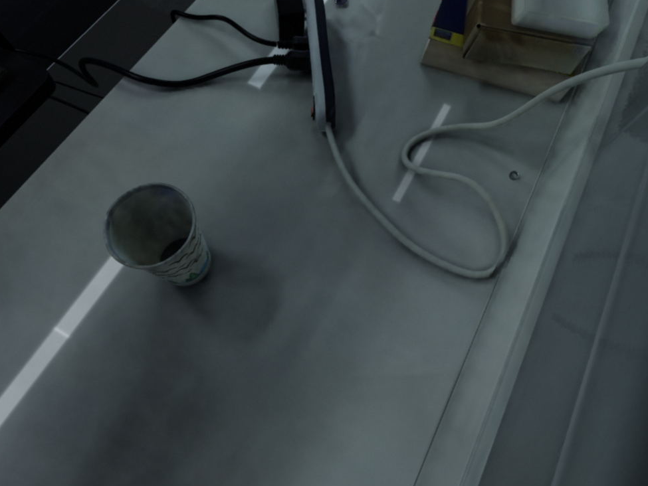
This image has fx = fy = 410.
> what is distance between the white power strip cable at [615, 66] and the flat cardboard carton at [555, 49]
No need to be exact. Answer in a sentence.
distance from the white power strip cable at [615, 66] to the flat cardboard carton at [555, 49] is roughly 19 centimeters
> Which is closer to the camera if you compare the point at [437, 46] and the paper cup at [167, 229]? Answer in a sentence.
In the comparison between the point at [437, 46] and the paper cup at [167, 229], the closer to the camera is the paper cup at [167, 229].
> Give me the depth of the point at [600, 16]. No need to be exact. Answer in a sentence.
The point at [600, 16] has a depth from the camera of 49 centimeters.
